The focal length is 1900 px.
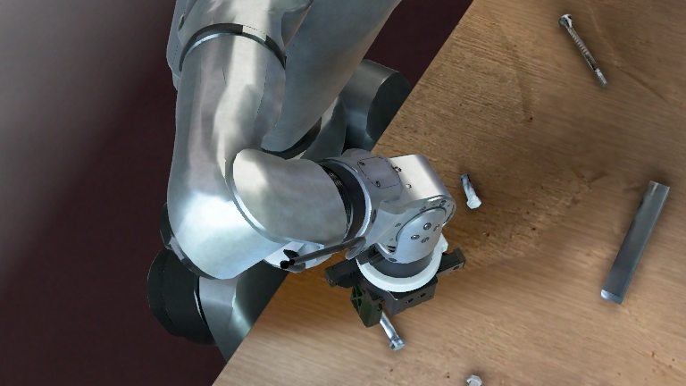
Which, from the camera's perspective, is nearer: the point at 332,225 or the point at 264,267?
the point at 332,225

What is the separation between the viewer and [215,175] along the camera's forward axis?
112.1cm

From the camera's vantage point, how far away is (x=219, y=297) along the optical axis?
5.175 feet

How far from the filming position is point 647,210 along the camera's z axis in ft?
5.073

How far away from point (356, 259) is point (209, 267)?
0.245m

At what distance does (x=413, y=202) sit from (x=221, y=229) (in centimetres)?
19.1

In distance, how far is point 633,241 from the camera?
152.7 centimetres

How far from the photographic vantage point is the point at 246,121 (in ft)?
3.821

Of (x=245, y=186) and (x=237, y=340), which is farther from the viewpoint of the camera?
(x=237, y=340)

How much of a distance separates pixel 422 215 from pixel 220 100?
0.191m

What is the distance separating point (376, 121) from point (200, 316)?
0.254 m

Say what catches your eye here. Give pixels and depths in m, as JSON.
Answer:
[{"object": "long screw", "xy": [581, 46], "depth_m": 1.662}, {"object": "grey metal bar", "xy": [625, 262], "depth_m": 1.515}]

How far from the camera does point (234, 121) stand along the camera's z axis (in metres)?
1.157

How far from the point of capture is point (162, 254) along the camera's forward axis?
1636 mm

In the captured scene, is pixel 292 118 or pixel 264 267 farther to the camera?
pixel 264 267

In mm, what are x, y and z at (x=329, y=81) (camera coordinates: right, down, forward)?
(-10, -84, 1434)

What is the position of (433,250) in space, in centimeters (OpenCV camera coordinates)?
(6.5, 4.1, 136.7)

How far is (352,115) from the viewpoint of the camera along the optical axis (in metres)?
1.709
